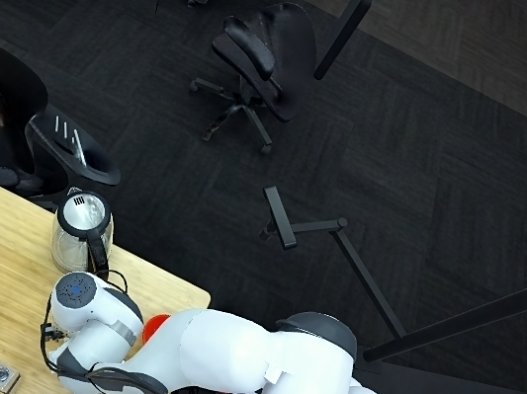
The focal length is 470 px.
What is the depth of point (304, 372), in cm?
61.4
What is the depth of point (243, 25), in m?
2.081
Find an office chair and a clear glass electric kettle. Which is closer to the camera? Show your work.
Office chair: pixel (28, 108), depth ≈ 153.8 cm
Clear glass electric kettle: pixel (88, 213), depth ≈ 108.5 cm
Compare the depths: 108.5 < 153.8
Answer: clear glass electric kettle
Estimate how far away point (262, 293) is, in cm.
224.0
